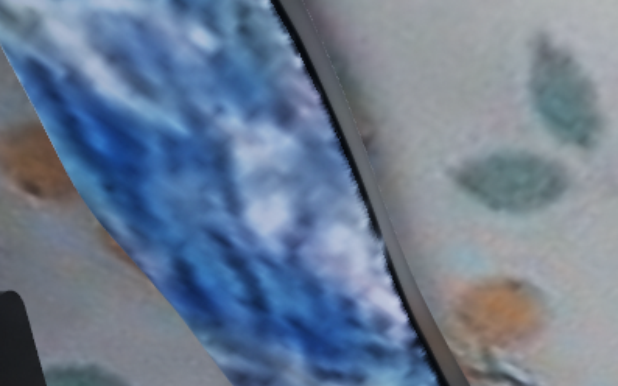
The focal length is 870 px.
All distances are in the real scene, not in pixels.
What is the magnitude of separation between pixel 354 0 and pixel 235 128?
0.04 metres

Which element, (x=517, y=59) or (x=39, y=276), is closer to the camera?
(x=517, y=59)

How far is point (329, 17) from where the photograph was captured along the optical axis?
17.5 cm

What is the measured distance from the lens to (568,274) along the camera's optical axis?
207 millimetres

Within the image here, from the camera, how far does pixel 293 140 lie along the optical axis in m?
0.17

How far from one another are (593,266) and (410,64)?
69 millimetres

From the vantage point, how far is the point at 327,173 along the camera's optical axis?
0.558 feet

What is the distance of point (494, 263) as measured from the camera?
206mm

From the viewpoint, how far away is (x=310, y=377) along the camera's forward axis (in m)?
0.20

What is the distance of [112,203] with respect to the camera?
177 mm

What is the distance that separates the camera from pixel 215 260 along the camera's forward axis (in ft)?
0.60

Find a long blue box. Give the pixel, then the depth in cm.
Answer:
(246, 175), 17.1 cm

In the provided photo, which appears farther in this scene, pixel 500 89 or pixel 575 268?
pixel 575 268

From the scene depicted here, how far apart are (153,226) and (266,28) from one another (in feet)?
0.16

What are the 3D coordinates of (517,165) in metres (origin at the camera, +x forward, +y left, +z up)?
(0.191, -0.046, 0.006)

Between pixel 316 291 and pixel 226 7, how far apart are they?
2.57 inches

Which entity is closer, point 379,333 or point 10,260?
point 379,333

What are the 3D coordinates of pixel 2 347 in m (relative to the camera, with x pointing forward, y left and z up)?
(0.084, 0.028, -0.014)
